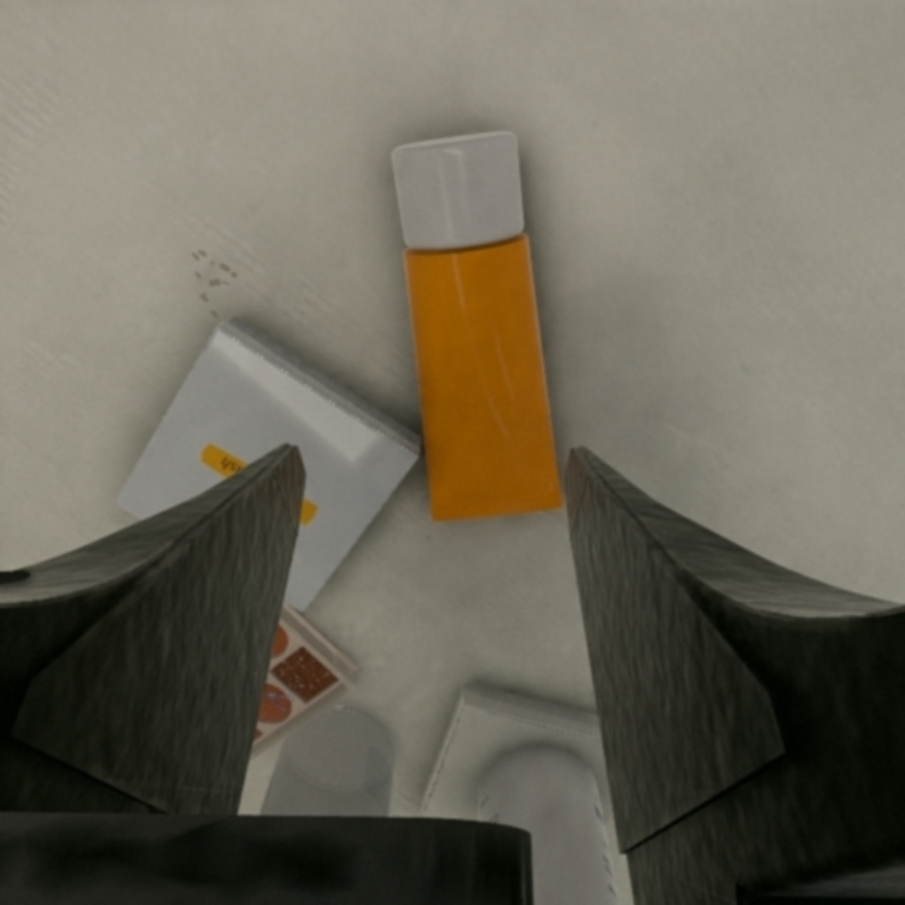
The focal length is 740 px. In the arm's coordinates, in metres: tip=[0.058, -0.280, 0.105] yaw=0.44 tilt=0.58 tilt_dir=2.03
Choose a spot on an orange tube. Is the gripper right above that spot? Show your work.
Orange tube: at (482, 323)
Where the gripper would land: (442, 346)
Error right in the image ≈ 0.011 m
Error up in the image ≈ 0.007 m
Image right, in the arm's axes = (cos(yaw), sin(yaw)) = (cos(0.44), sin(0.44)) = (0.905, 0.426)
Image up, in the arm's axes = (-sin(yaw), cos(yaw)) = (-0.426, 0.905)
Move = error right × image right + error up × image up = 0.011 × (0.905, 0.426) + 0.007 × (-0.426, 0.905) = (0.007, 0.011) m
Goal = tip + move = (0.058, -0.280) + (0.007, 0.011) = (0.065, -0.269) m
Distance to move = √(0.007² + 0.011²) = 0.013 m
Lined up (within 0.02 m)? 0.013 < 0.02, so yes
